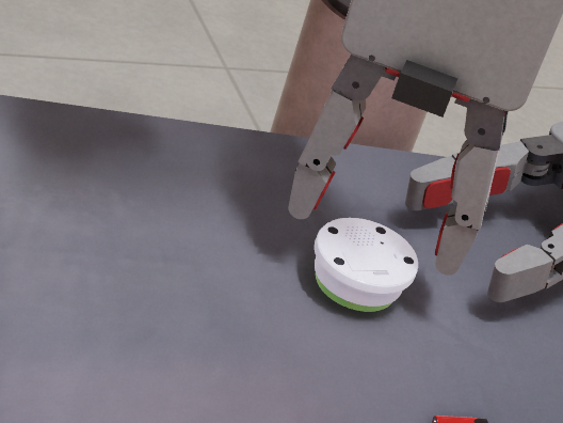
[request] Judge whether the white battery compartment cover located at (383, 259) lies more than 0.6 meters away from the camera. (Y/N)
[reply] Y.
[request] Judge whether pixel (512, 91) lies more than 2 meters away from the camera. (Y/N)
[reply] N.
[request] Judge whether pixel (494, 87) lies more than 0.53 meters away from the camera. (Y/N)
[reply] Y.
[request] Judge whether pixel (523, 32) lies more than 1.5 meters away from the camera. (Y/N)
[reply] N.
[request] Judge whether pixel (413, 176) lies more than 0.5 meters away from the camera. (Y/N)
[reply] Y.
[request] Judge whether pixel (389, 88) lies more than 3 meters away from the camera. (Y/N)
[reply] N.
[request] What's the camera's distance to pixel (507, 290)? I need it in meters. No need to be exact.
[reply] 1.03 meters.
